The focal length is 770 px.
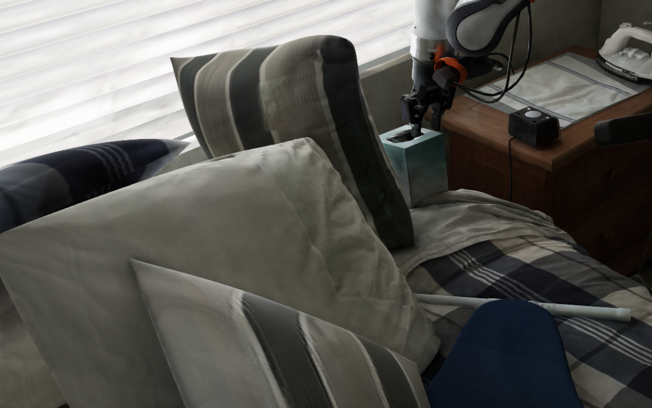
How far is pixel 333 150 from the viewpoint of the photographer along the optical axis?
135.3cm

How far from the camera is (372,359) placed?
3.098ft

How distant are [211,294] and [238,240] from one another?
159mm

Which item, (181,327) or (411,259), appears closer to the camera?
(181,327)

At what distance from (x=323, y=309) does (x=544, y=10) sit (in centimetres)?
163.7

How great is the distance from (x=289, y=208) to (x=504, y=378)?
389 mm

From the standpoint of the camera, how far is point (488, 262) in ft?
4.685

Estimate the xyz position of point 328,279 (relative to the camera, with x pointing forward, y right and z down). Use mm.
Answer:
(1077, 4, 106)

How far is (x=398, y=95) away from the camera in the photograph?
2.109m

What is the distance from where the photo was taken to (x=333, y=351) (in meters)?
0.880

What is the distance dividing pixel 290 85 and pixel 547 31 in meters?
1.370

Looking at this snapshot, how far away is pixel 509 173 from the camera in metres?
2.000

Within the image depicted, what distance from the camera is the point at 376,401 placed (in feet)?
2.772

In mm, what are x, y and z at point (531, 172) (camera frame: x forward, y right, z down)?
(1935, 520, -80)

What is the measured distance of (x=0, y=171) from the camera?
1112mm

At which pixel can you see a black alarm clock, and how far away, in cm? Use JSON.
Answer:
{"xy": [537, 130], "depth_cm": 182.6}

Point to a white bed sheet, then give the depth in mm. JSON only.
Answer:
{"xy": [449, 221], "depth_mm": 1521}

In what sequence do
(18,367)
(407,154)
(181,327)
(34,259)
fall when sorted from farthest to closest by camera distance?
(407,154) → (18,367) → (34,259) → (181,327)

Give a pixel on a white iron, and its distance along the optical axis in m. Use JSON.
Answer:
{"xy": [640, 71], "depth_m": 2.090}

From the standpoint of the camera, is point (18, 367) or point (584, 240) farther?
point (584, 240)
